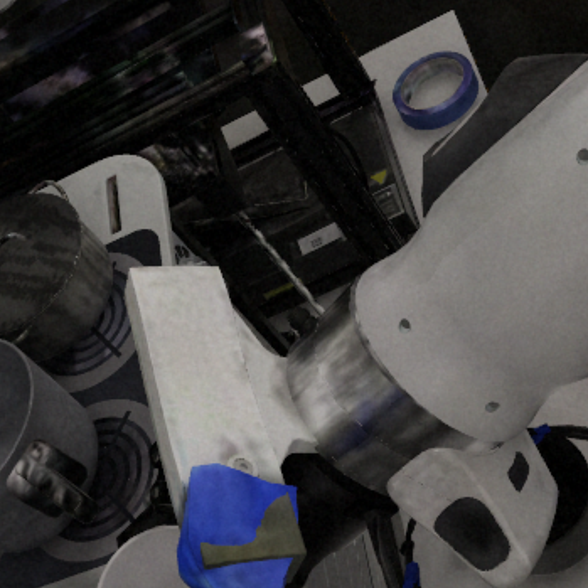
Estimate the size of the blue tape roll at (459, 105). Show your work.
True size ≈ 10.3 cm
Edges: (397, 109), (475, 71)
Size in the image = √((475 - 397)² + (109 - 71)²) = 87 px
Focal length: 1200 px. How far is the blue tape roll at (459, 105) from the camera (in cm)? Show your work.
Depth = focal length · true size / size in the image = 1200 · 10.3 / 87 = 142.1 cm
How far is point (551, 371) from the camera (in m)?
0.42
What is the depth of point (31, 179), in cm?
105.8
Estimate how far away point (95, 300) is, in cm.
85.7
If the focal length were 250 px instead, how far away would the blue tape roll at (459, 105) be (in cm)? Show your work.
Depth = focal length · true size / size in the image = 250 · 10.3 / 87 = 29.6 cm
